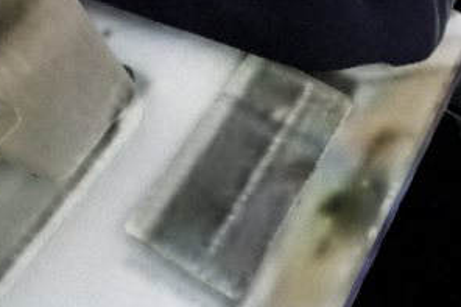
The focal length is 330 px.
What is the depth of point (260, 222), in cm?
14.4
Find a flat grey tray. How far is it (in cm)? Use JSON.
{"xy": [263, 151], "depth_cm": 15.4}
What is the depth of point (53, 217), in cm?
14.5
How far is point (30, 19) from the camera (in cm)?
10.9
